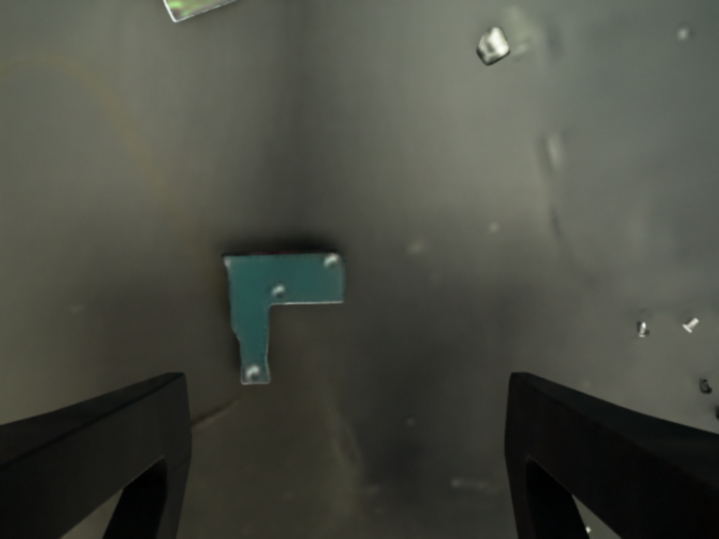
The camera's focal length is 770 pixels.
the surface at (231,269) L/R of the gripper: Left
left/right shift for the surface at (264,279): Left: 17 mm
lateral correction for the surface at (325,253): Left: 5 mm
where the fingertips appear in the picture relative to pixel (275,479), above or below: Above
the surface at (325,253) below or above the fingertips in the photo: Above
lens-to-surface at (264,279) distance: 155 mm
